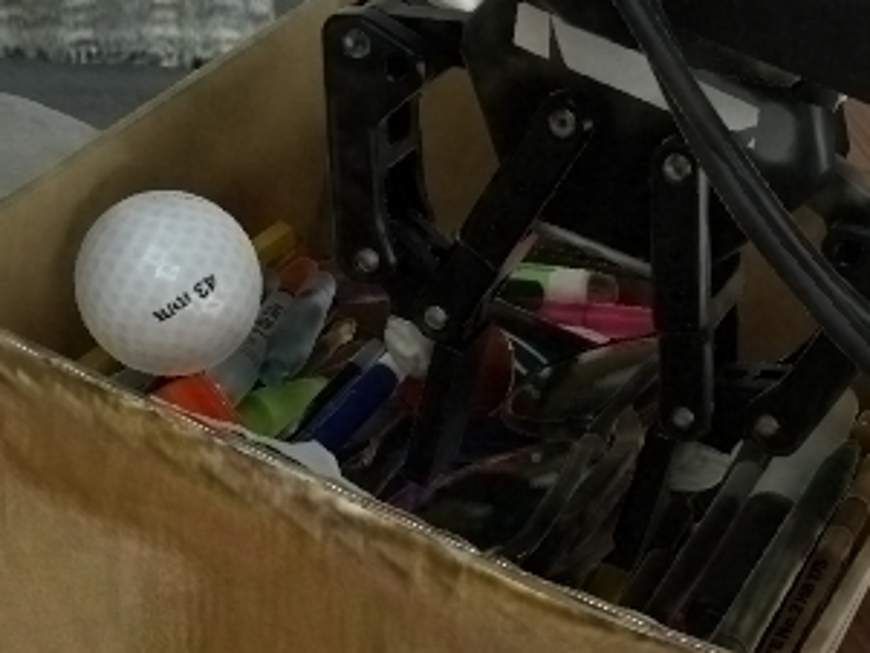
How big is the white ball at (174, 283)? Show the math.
True span ≈ 4.2 cm
Endpoints: (75, 283), (262, 283)
Apparent span = 262 − 75 = 187 px
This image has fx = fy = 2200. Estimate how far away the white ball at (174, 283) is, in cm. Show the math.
Distance = focal length × true span / apparent span = 2200 × 4.2 / 187 = 49.4 cm
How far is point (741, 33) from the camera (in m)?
0.352
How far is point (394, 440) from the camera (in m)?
0.545
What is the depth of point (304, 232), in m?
0.653
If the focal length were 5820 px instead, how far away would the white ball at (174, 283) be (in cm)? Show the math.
Distance = focal length × true span / apparent span = 5820 × 4.2 / 187 = 130.7 cm
